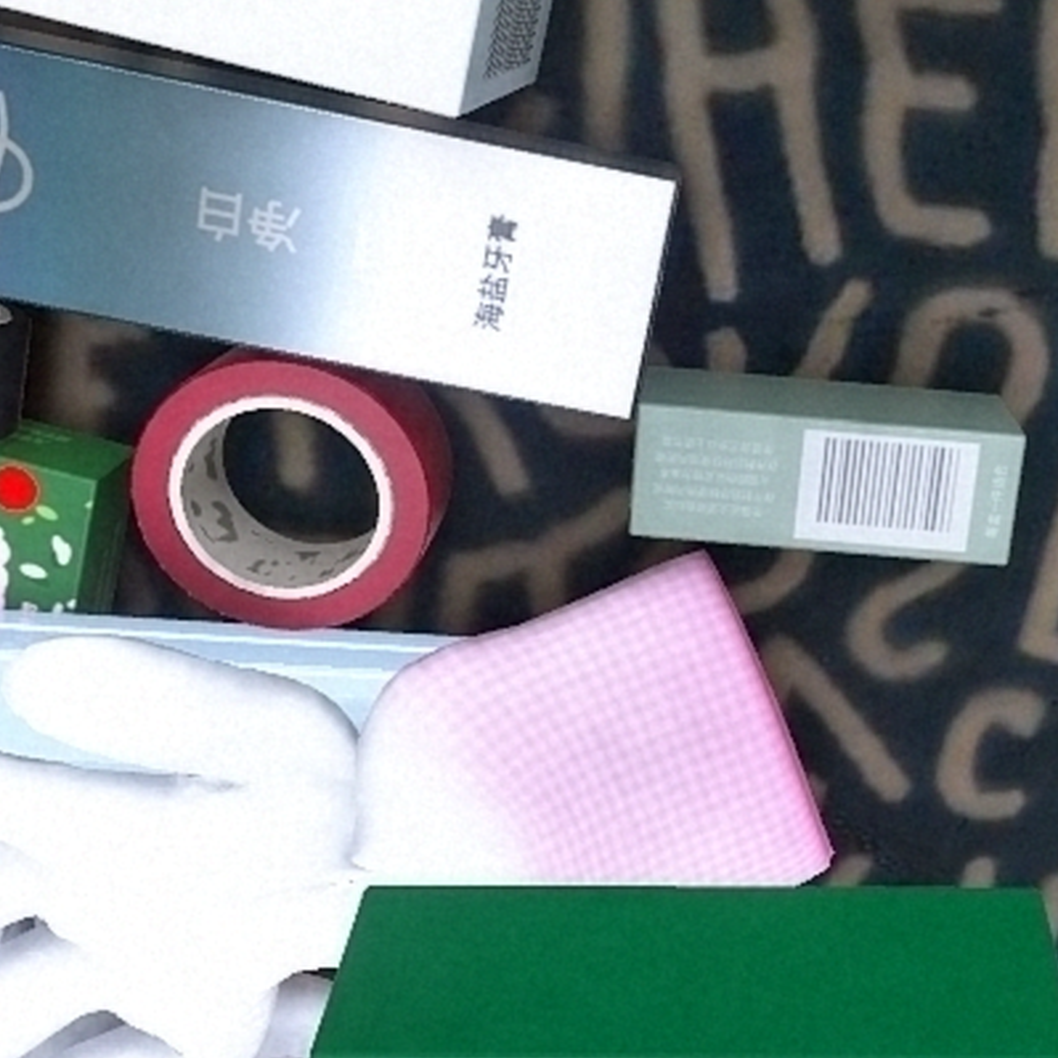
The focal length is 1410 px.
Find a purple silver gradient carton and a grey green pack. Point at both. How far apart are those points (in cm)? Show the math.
Purple silver gradient carton: at (518, 261), depth ≈ 21.0 cm
Grey green pack: at (902, 502), depth ≈ 21.5 cm
Difference across the image ≈ 6.8 cm
Depth difference = 21.5 - 21.0 = 0.5 cm
Distance = √(difference across the image² + depth difference²) = √(6.8² + 0.5²) = 6.8 cm
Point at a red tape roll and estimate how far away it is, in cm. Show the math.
Position in the image: (279, 582)
Edges: (132, 463), (439, 523)
Size in pixels = √((439 - 132)² + (523 - 463)²) = 313 px
True size ≈ 4.8 cm
Distance from the camera = focal length · true size / size in pixels = 1410 · 4.8 / 313 = 21.6 cm
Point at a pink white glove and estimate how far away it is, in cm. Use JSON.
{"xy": [189, 908], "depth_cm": 21.3}
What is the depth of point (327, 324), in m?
0.212
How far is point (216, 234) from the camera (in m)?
0.209
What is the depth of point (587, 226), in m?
0.208
